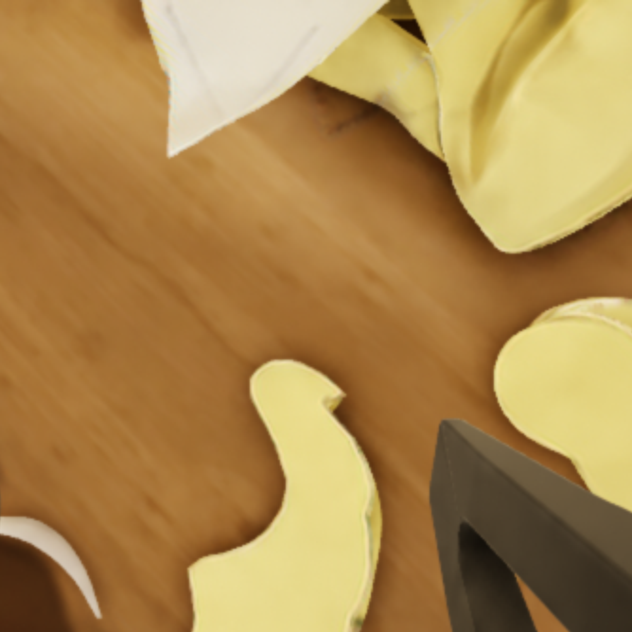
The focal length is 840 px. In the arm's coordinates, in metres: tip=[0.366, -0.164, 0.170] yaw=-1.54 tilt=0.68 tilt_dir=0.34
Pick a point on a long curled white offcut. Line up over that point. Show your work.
Long curled white offcut: at (59, 547)
Spot straight below the gripper: (333, 448)
Gap right in the image ~ -0.093 m
Gap up in the image ~ -0.033 m
Image right, in the arm's axes = (cos(yaw), sin(yaw)) = (cos(-1.54), sin(-1.54)) = (0.031, -1.000)
Image up, in the arm's axes = (-sin(yaw), cos(yaw)) = (1.000, 0.031)
Move = gap right * image right + gap up * image up = -0.093 * (0.031, -1.000) + (-0.033) * (1.000, 0.031) = (-0.036, 0.092) m
New position = tip + move = (0.366, -0.164) + (-0.036, 0.092) = (0.330, -0.072) m
Distance to move = sqrt((-0.036)**2 + 0.092**2) = 0.099 m
Lined up to begin with (within 0.02 m)? 0.099 >= 0.02, so no
